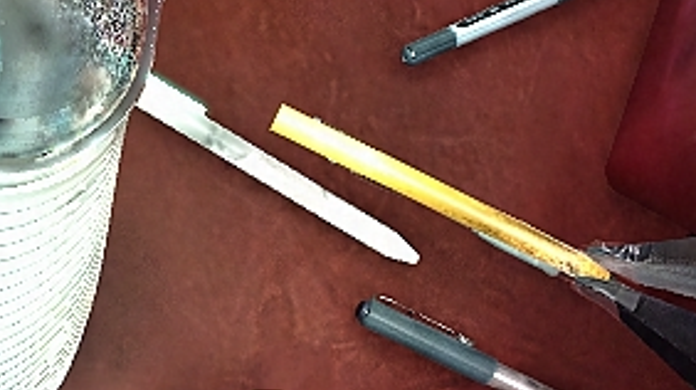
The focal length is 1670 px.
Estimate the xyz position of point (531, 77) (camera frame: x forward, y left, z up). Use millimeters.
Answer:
(694, -77, 49)

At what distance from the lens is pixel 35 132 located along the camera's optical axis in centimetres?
34.1

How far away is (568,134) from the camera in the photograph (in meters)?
0.693

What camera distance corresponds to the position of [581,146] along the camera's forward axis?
27.31 inches

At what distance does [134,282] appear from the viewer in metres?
0.608

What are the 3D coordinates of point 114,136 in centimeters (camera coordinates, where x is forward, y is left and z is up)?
(37.6, 5.2, 1.3)

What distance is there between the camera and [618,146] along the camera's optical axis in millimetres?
690

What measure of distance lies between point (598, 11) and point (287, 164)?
0.164 metres

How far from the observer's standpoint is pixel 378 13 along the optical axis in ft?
2.218

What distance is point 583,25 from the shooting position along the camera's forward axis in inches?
27.99

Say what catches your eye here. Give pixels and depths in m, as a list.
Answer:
- red box (670, 129): 0.648 m
- yellow pencil (541, 248): 0.567 m

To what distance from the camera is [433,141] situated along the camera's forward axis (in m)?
0.669
